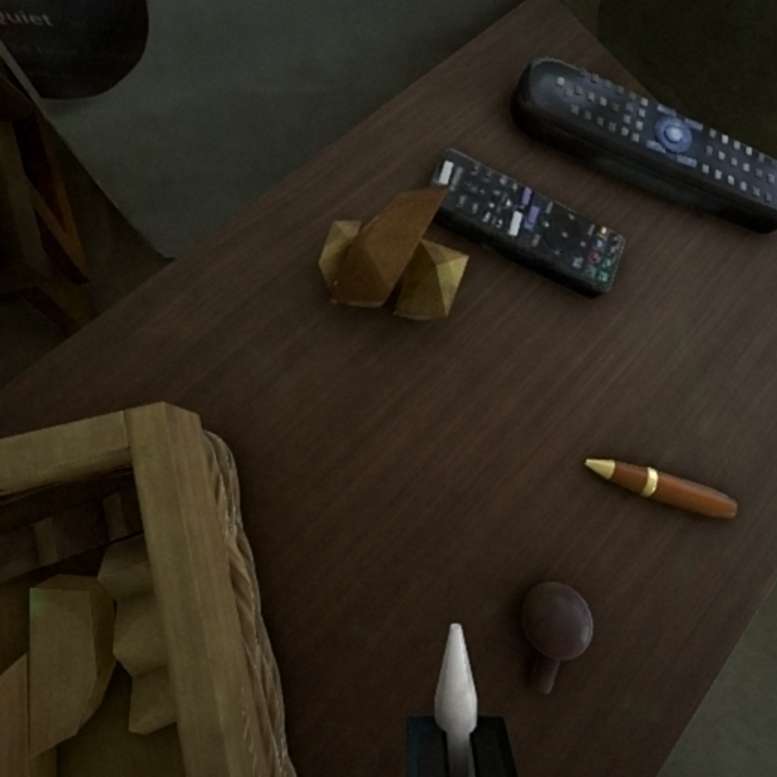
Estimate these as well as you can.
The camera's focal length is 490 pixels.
Question: Tell me whether the hand should shift up or down, as the wrist camera sees it, to point at the large black remote control seen at (581, 97). Tell me briefly.
Answer: Should be up.

Question: how far left or right do the fingers have to go to be in line with the golden-brown angular ornament
Measure in inches. Tell me briefly.
Answer: Maybe 1.3 inches left.

Question: if the hand moves 7 inches straight ahead, does it still fall short of the sphere-shaped toy
Answer yes or no.
Answer: No

Question: Is it a move to the right to line the TCP up with the small black remote control seen at (557, 253)? Answer yes or no.
Answer: Yes

Question: How far is the large black remote control seen at (581, 97) in front of your fingers, counting only the gripper's forward direction? Measure in inches. Tell me briefly.
Answer: Looks like 9.4 inches.

